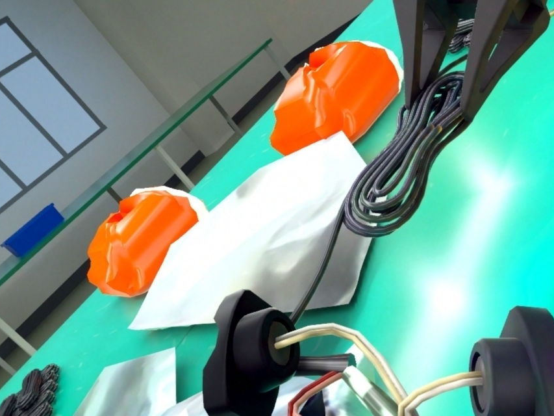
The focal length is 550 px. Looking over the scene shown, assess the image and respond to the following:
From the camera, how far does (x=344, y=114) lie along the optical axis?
880 millimetres

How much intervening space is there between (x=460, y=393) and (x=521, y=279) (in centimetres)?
10.1

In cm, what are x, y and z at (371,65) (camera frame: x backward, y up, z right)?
(-93.0, 24.2, 16.2)

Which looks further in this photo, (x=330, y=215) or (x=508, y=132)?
(x=330, y=215)

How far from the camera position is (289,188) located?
0.859 meters

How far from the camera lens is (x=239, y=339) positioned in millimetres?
197

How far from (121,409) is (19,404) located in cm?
31.8

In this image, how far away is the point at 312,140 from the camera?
0.911 metres

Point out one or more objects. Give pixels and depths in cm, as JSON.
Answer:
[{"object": "hank", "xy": [27, 388], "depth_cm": 87.4}, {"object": "orange bag", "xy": [360, 91], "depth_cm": 90.3}, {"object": "black wire harness", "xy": [381, 165], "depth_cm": 27.1}, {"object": "black housing", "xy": [241, 333], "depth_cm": 19.8}]

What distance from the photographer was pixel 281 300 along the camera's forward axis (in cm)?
61.0

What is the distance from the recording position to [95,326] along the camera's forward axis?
3.473 feet

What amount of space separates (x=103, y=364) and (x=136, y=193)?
36.6cm

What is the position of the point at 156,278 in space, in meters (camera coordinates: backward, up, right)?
(-0.902, -0.116, -0.198)

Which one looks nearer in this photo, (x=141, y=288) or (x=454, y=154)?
(x=454, y=154)

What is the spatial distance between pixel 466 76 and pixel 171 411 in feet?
1.275

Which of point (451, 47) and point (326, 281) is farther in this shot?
point (451, 47)

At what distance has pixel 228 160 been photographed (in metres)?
1.540

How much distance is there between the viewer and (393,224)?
253mm
